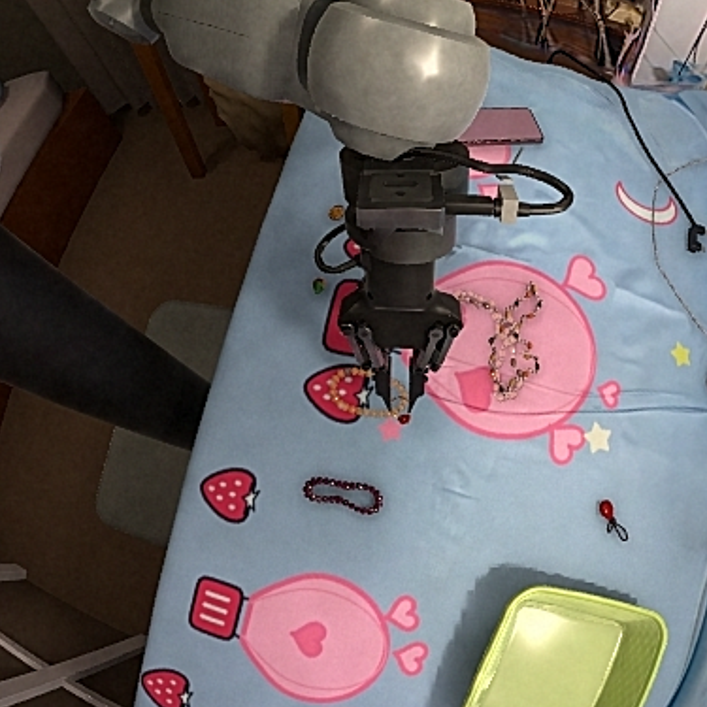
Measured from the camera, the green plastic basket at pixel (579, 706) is three hundred fifty millimetres away.
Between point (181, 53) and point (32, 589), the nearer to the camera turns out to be point (181, 53).
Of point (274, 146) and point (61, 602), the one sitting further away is point (274, 146).
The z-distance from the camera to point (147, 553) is one thousand one hundred twenty-two millimetres.
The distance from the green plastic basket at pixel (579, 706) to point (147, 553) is one thousand one hundred forty millimetres.
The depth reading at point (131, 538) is one thousand one hundred forty-one millimetres.
